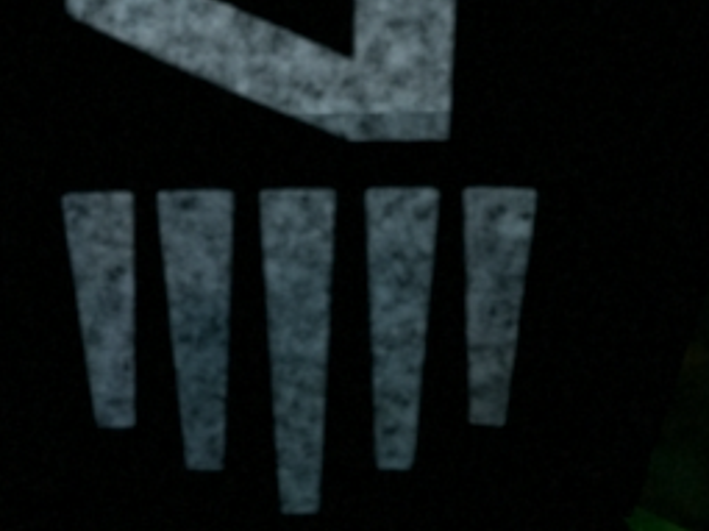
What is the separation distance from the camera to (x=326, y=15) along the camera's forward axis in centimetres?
6.0

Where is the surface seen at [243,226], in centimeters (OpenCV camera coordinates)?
(-0.7, -0.3, 6.4)

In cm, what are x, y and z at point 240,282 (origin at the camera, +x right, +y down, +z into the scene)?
(-0.8, 0.1, 6.6)

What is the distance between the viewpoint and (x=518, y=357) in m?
0.069

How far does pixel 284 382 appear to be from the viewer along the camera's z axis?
2.72 inches

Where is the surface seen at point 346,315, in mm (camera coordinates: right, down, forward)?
(-1, 3, 67)

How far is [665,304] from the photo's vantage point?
0.065m

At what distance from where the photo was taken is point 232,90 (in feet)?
0.200

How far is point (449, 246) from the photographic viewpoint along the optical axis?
0.216ft

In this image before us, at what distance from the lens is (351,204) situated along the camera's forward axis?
0.064 metres

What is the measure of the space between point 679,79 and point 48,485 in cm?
5.0

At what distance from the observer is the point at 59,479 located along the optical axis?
0.229ft

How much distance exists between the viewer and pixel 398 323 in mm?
68
